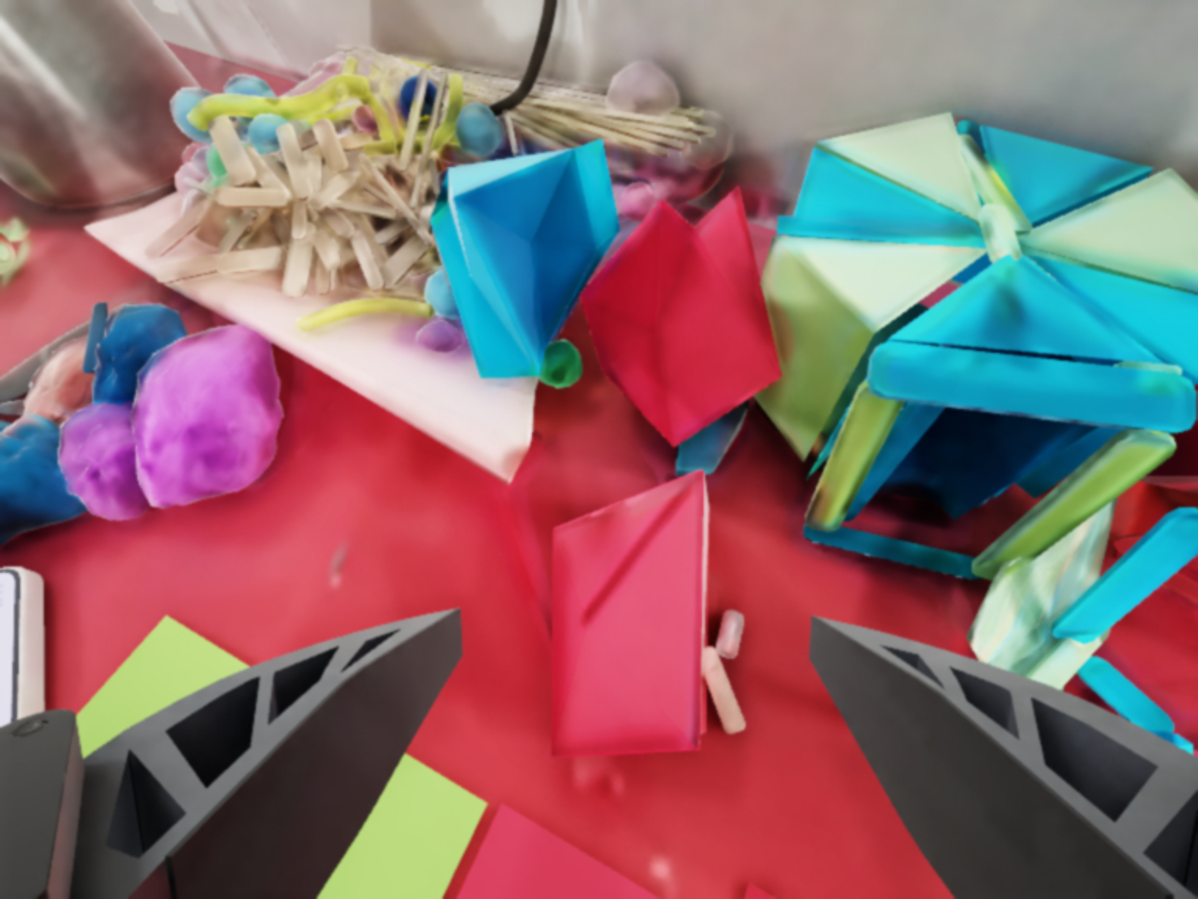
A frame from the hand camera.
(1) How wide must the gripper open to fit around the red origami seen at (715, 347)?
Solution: 67mm
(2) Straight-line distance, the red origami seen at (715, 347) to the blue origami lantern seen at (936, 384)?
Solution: 81mm
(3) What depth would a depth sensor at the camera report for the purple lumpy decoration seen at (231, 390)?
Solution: 233mm
